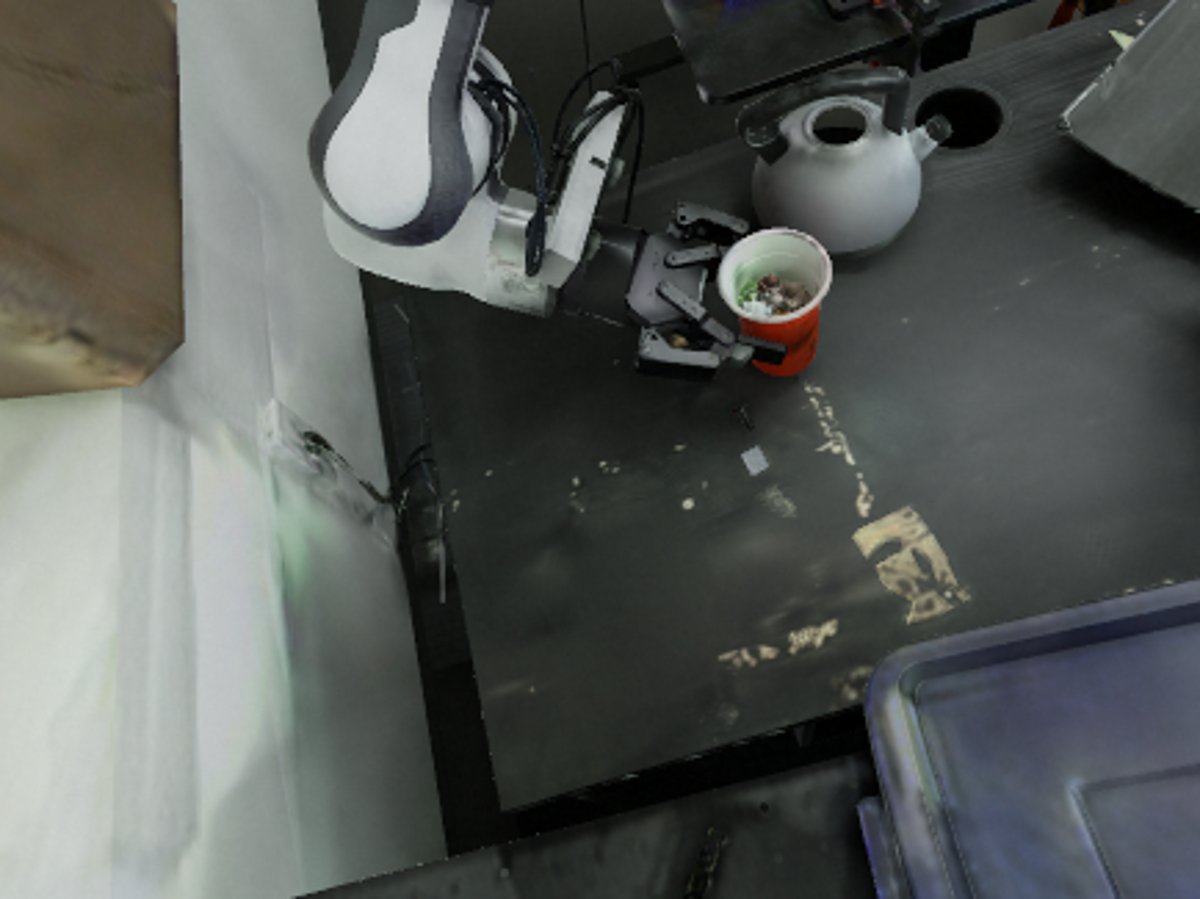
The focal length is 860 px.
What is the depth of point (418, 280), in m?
0.640
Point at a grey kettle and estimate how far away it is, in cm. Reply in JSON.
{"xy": [800, 186], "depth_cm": 67.5}
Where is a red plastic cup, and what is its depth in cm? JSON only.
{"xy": [745, 261], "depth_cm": 62.9}
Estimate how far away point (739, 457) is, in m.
0.657
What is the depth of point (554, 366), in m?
0.727
